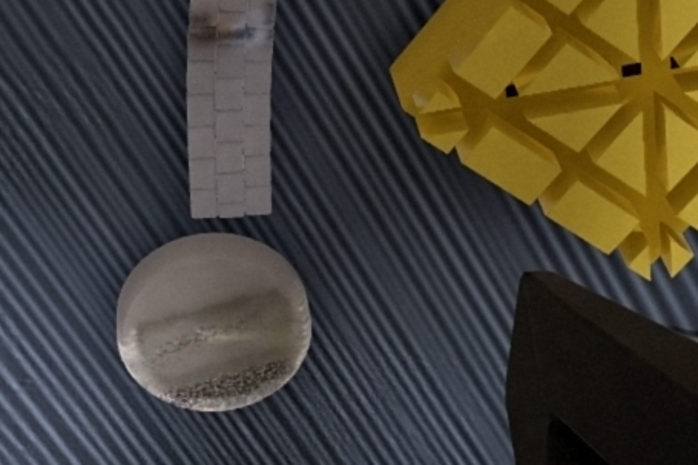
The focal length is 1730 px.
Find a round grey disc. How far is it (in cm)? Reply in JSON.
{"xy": [212, 289], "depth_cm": 28.0}
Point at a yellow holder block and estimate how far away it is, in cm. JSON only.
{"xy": [546, 92], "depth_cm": 25.5}
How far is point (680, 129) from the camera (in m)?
0.252
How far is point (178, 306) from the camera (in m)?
0.281
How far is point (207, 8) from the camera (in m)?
0.260
